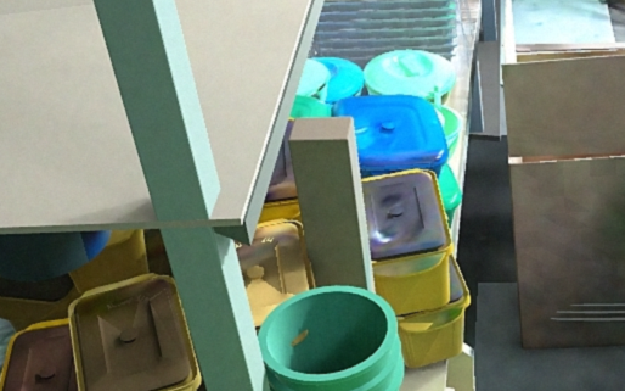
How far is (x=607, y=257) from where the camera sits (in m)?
2.464

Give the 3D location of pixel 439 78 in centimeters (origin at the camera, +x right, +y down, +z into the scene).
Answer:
(25.7, -23.6, 228.6)

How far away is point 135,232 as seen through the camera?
5.106 feet

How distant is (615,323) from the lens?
2574 mm

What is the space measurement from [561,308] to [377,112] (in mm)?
859

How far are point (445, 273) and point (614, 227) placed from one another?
2.986 feet

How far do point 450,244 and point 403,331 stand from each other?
176mm

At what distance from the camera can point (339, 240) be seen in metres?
1.389

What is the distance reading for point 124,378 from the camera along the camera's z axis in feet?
4.196

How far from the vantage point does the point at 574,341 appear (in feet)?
8.600

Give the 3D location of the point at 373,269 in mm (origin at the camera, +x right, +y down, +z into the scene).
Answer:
(86, 104, 1591)

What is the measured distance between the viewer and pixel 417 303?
5.433 ft

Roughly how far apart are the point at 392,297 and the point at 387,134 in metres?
0.363

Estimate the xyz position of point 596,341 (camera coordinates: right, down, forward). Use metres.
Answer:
(0.660, 0.340, 2.613)

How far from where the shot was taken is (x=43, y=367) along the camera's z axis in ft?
4.982

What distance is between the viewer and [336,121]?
1334 mm

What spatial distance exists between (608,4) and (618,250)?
5.738ft

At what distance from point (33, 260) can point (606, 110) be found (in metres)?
1.283
